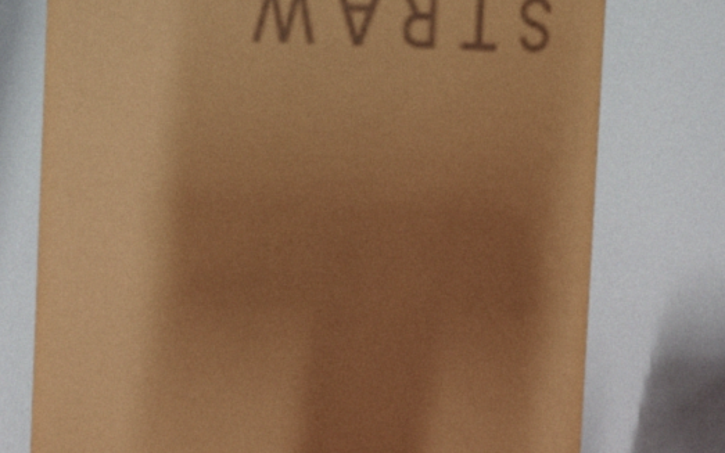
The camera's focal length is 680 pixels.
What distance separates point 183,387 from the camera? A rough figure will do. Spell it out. three inches
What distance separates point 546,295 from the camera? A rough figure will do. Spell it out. three inches
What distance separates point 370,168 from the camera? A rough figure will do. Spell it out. three inches
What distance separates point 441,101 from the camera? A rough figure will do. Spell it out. three inches
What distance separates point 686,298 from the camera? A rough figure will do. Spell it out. six inches
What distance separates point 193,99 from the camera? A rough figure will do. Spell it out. three inches
